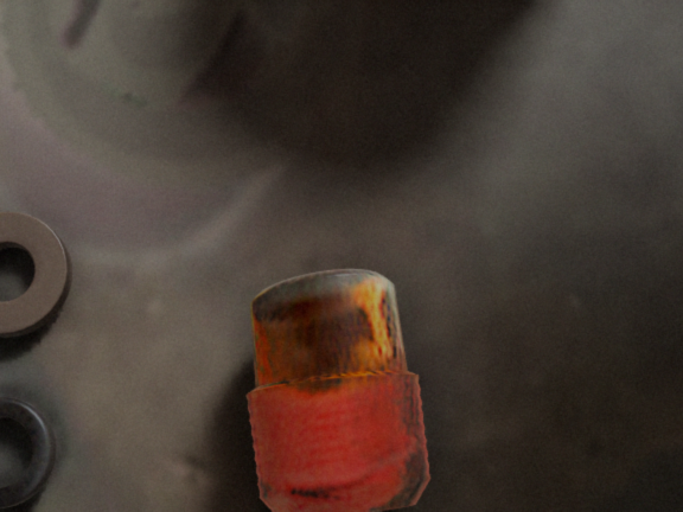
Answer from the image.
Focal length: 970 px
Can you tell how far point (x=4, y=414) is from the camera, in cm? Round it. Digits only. 18
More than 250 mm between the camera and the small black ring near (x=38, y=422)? Nope
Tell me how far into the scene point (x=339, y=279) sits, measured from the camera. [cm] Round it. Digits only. 16
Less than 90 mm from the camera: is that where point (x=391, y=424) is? Nope
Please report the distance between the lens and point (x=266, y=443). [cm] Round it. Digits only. 16
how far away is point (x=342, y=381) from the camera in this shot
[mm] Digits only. 158
